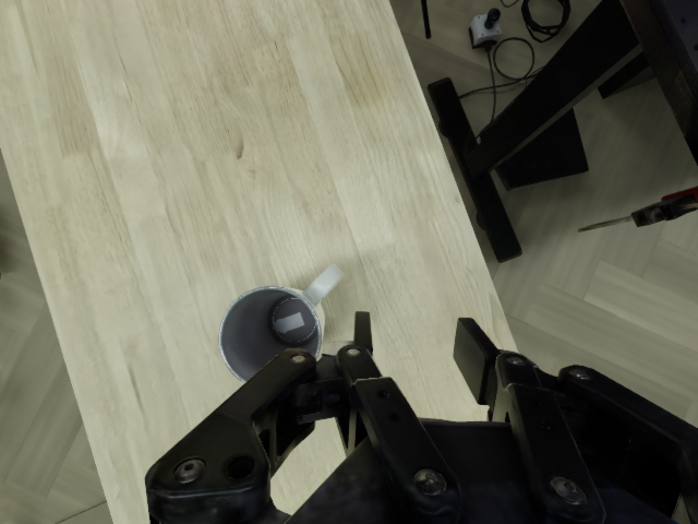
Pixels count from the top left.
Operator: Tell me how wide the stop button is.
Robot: 0.098 m.
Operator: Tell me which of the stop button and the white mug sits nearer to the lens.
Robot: The white mug.
